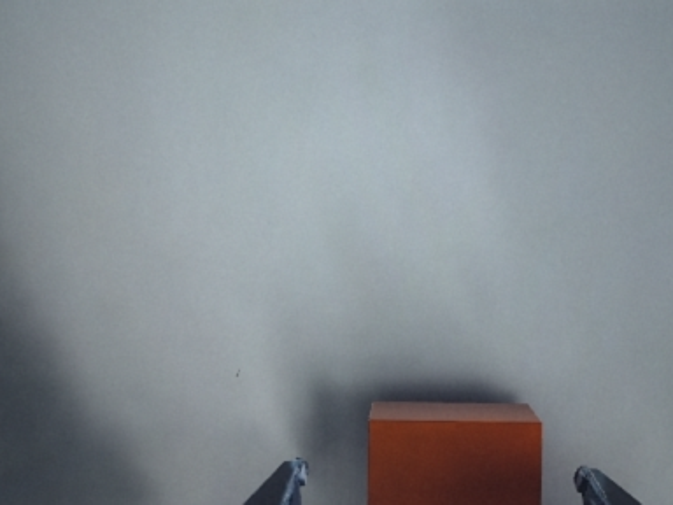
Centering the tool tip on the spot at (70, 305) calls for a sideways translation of 76 mm left.
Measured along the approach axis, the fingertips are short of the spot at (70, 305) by 27 mm.
